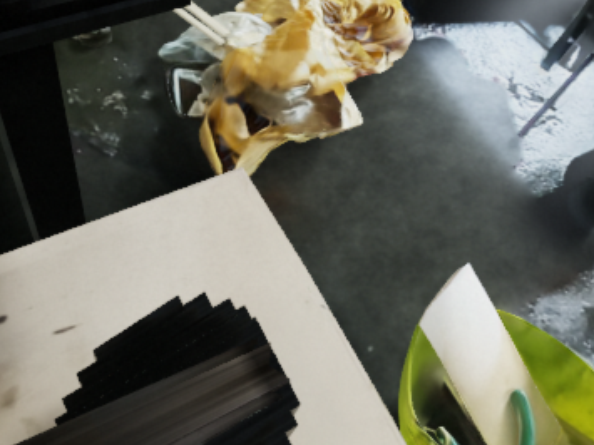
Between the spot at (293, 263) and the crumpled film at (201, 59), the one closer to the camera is the spot at (293, 263).
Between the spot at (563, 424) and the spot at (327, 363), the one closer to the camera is the spot at (327, 363).
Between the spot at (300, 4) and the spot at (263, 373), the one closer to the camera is the spot at (263, 373).
